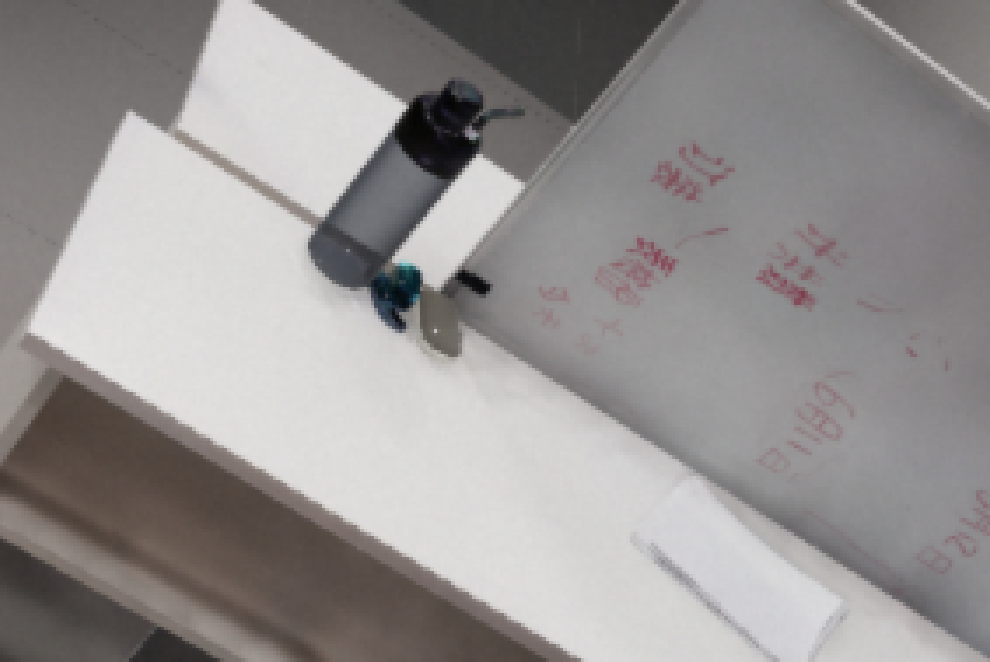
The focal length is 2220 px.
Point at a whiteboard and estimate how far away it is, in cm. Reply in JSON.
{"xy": [697, 292], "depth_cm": 227.0}
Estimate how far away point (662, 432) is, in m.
2.391
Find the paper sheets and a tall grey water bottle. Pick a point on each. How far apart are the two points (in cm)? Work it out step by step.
Paper sheets: pixel (767, 597), depth ≈ 233.5 cm
Tall grey water bottle: pixel (362, 232), depth ≈ 216.6 cm
Gap across the image ≈ 54.6 cm
Depth gap = 233.5 − 216.6 = 16.9 cm
Distance = √(gap across the image² + depth gap²) = √(54.6² + 16.9²) = 57.2 cm
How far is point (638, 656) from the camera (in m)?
2.141
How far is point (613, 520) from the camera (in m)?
2.260
